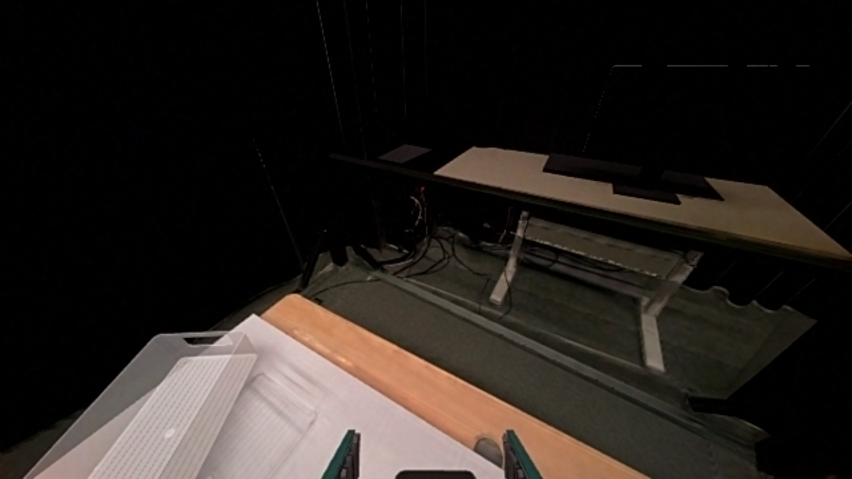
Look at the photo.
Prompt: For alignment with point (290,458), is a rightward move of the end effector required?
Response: Nope

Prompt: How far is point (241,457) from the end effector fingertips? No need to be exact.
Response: 41 centimetres

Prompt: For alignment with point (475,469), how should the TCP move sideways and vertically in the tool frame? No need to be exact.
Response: Right: 7 centimetres, then down: 18 centimetres

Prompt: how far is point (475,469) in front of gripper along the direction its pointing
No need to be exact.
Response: 23 centimetres

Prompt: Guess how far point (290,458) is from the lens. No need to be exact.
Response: 37 centimetres

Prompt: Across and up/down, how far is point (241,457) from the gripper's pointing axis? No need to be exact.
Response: Left: 27 centimetres, then down: 18 centimetres

